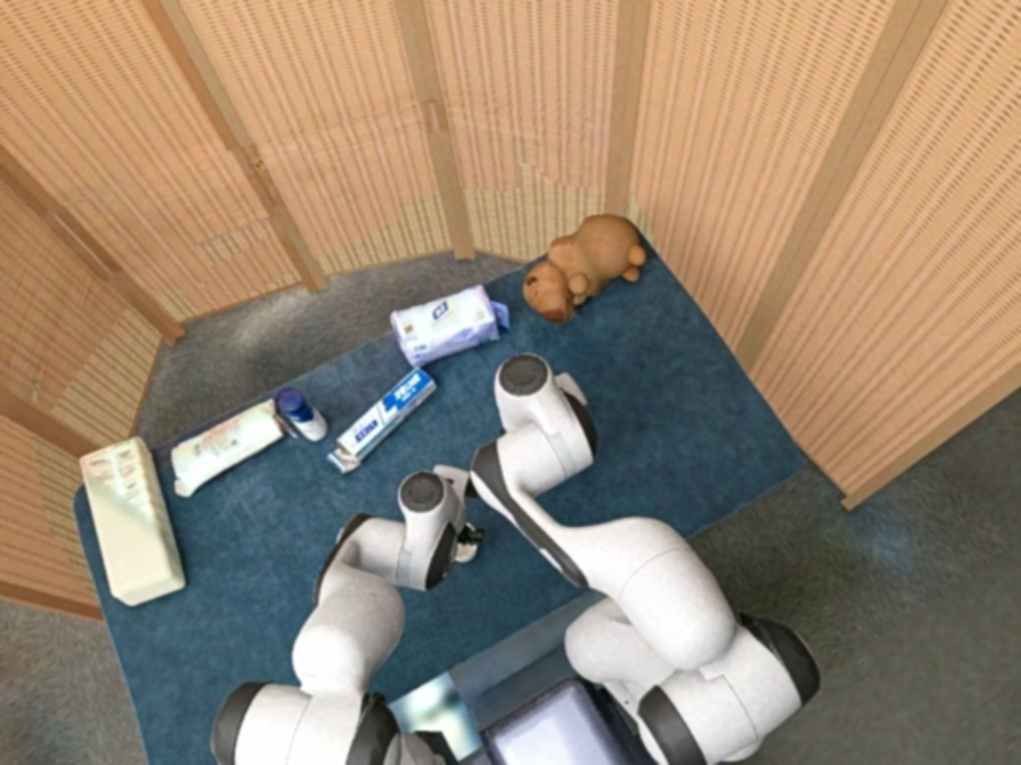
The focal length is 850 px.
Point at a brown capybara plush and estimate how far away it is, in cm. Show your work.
Location: (601, 246)
Endpoints: (525, 298), (637, 233)
Size in the image = sqrt((637 - 525)**2 + (298 - 233)**2) = 129 px
Physical size ~ 28.0 cm
Depth = focal length * physical size / size in the image = 850 * 28.0 / 129 = 184.5 cm
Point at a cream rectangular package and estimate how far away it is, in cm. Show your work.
Location: (140, 529)
Endpoints: (110, 445), (152, 598)
Size in the image = sqrt((152 - 110)**2 + (598 - 445)**2) = 159 px
Physical size ~ 33.2 cm
Depth = focal length * physical size / size in the image = 850 * 33.2 / 159 = 177.5 cm
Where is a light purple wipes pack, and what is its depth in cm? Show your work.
Location: (428, 335)
Endpoints: (398, 341), (502, 305)
Size in the image = sqrt((502 - 398)**2 + (341 - 305)**2) = 110 px
Physical size ~ 23.2 cm
Depth = focal length * physical size / size in the image = 850 * 23.2 / 110 = 179.3 cm
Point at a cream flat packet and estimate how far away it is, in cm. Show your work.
Location: (193, 473)
Endpoints: (175, 474), (280, 418)
Size in the image = sqrt((280 - 175)**2 + (474 - 418)**2) = 119 px
Physical size ~ 24.5 cm
Depth = focal length * physical size / size in the image = 850 * 24.5 / 119 = 175.0 cm
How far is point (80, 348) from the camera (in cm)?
233.1
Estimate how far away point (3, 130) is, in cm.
187.7
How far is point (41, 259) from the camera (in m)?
2.132
